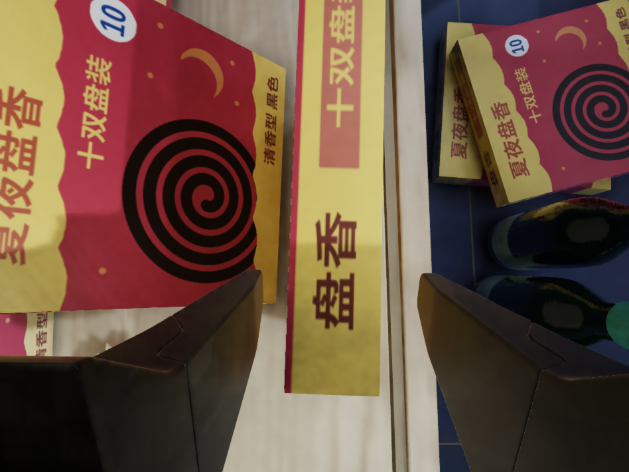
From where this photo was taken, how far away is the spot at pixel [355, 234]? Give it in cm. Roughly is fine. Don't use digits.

ten centimetres

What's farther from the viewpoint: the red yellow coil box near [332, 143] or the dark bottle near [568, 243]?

the dark bottle

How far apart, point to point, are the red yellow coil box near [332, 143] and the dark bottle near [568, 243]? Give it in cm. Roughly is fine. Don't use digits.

nineteen centimetres

